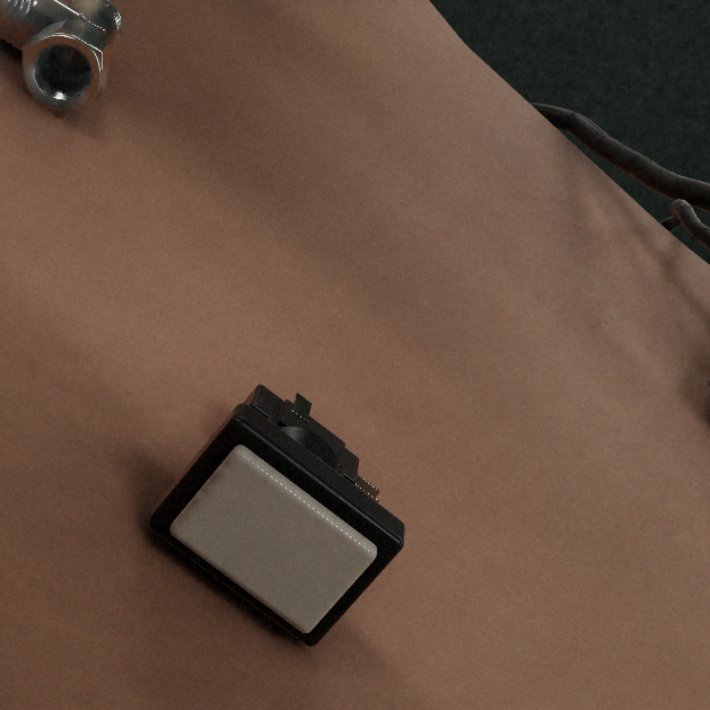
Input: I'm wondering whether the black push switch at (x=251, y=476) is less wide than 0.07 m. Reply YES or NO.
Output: YES
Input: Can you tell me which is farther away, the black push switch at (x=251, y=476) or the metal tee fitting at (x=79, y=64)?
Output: the metal tee fitting
